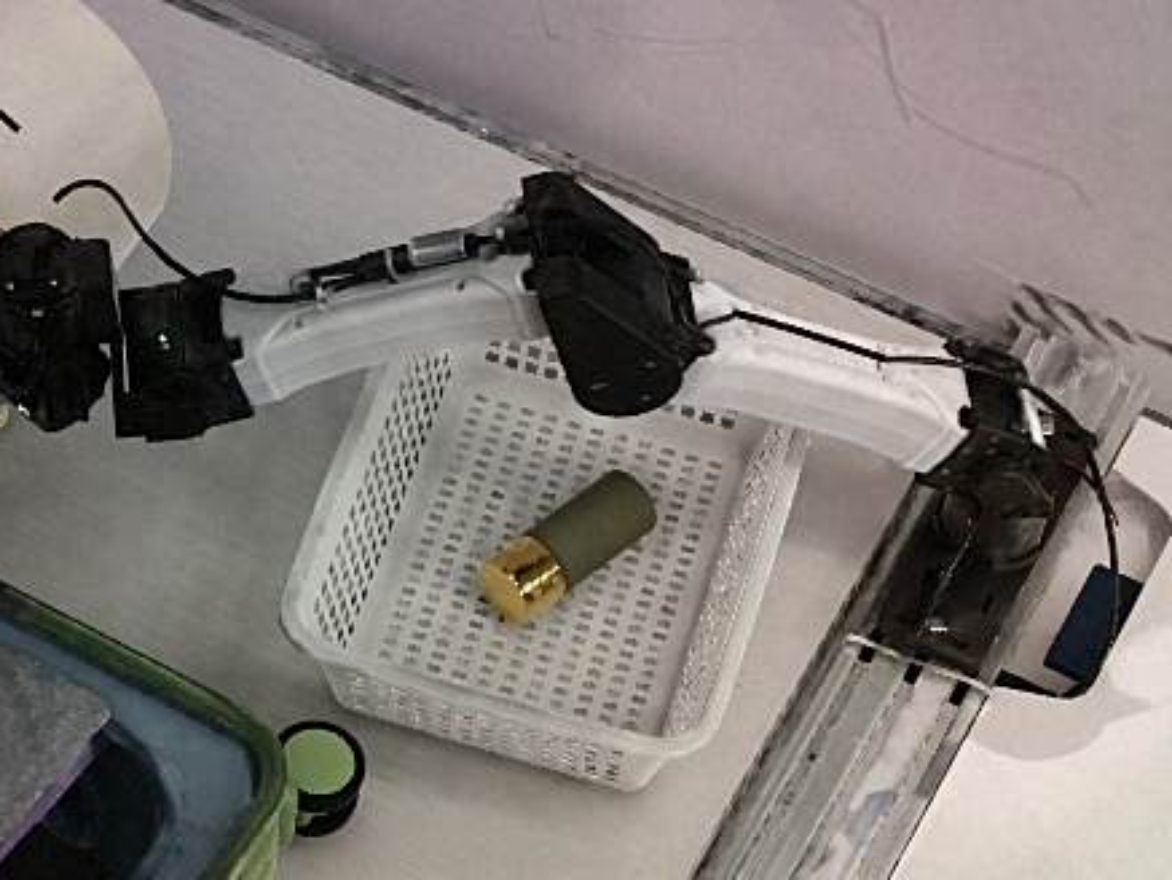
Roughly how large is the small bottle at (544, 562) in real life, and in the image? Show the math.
Real span ~ 12.0 cm
Opposite edges: (489, 603), (646, 489)
Span in the image = sqrt((646 - 489)**2 + (603 - 489)**2) = 194 px
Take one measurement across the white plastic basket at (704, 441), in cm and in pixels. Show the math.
Real span ~ 26.6 cm
Opposite edges: (324, 482), (753, 625)
Span in the image = sqrt((753 - 324)**2 + (625 - 482)**2) = 452 px
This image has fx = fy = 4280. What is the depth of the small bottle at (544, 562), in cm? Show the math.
Distance from the camera = focal length * real span / span in the image = 4280 * 12.0 / 194 = 264.7 cm
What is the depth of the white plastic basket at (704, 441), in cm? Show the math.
Distance from the camera = focal length * real span / span in the image = 4280 * 26.6 / 452 = 251.9 cm
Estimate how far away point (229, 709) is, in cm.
242.6
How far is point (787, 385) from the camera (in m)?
2.46
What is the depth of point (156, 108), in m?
2.60
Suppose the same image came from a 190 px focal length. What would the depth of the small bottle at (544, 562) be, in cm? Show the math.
Distance from the camera = focal length * real span / span in the image = 190 * 12.0 / 194 = 11.8 cm
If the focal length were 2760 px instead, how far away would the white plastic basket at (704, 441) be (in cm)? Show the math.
Distance from the camera = focal length * real span / span in the image = 2760 * 26.6 / 452 = 162.4 cm
